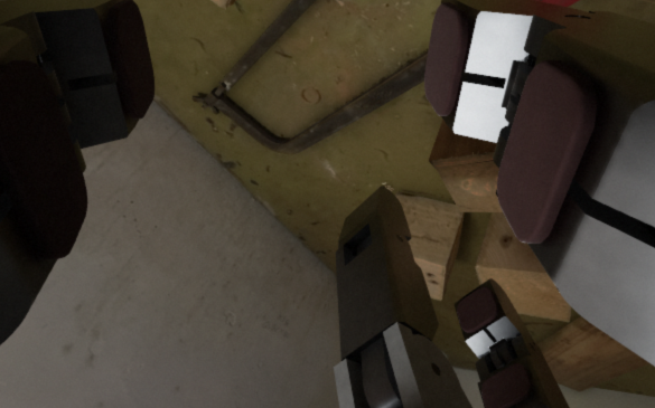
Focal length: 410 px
Is the spot at (585, 205) nearer the camera than the hacksaw seen at (315, 134), or is it the reverse?
Answer:
The spot at (585, 205) is nearer.
What's the depth to the spot at (255, 187) (inches)?
Answer:
The depth is 23.7 inches.
Estimate how far from the lens the spot at (380, 114) is. (in inches)
Answer:
Roughly 15.8 inches.
What's the distance to the spot at (315, 271) from the camera position (inches)?
Answer:
Estimated at 26.8 inches.
